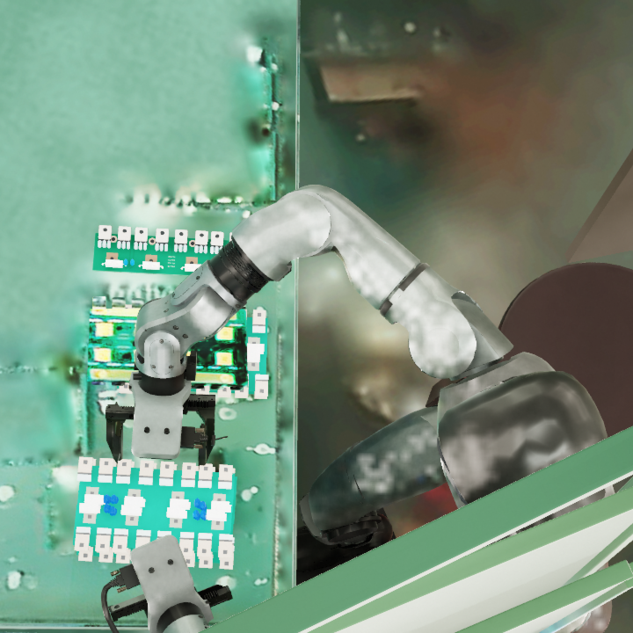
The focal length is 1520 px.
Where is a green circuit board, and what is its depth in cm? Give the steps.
Position in the image: (184, 256)
Endpoints: (160, 274), (163, 228)
Size in pixels = sqrt((163 - 160)^2 + (274 - 228)^2) = 46 px
Physical size ≈ 5.4 cm
Depth = focal length * physical size / size in pixels = 1520 * 5.4 / 46 = 178.4 cm
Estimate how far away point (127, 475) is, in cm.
165.1
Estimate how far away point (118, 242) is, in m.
1.767
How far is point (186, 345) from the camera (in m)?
1.550
